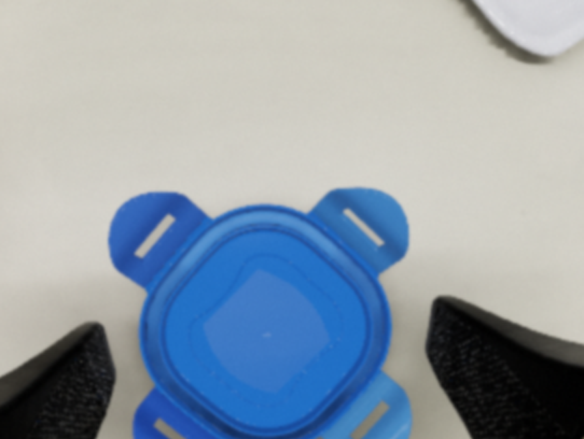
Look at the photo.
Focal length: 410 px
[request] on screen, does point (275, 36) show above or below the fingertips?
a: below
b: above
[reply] b
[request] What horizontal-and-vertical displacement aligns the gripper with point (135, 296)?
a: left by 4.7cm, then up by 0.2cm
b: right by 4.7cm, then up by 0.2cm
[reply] a
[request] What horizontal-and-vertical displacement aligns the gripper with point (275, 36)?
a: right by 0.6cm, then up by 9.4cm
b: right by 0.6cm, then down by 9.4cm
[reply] a
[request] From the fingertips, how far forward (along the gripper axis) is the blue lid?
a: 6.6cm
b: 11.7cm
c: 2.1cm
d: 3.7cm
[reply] c
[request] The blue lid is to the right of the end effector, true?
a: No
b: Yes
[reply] b
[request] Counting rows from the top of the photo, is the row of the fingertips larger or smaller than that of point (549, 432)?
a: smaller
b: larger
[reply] a
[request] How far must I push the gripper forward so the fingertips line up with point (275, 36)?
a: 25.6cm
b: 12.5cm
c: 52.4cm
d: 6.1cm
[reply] d
